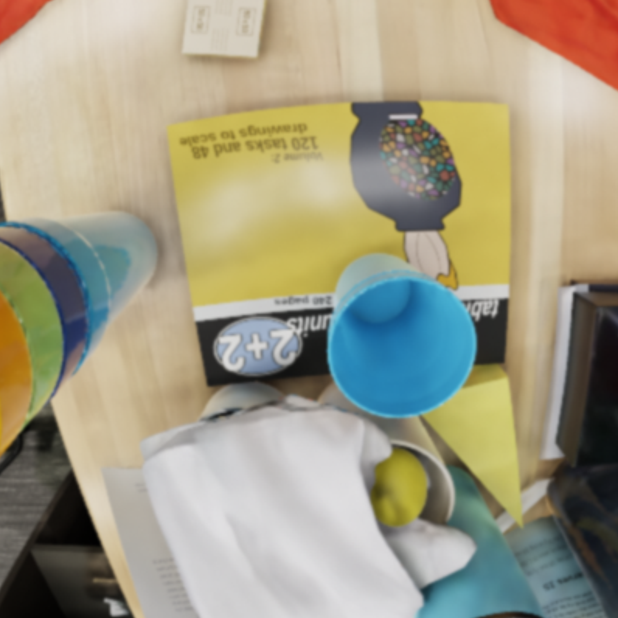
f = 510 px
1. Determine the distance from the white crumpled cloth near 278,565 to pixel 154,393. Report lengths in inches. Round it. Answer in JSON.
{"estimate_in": 7}
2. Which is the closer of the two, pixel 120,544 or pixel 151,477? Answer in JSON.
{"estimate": "pixel 151,477"}
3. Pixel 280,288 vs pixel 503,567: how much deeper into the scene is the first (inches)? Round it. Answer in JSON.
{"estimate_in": 3}
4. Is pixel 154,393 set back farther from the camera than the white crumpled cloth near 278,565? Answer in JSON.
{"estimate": true}
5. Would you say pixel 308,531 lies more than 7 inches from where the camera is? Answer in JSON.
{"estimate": true}
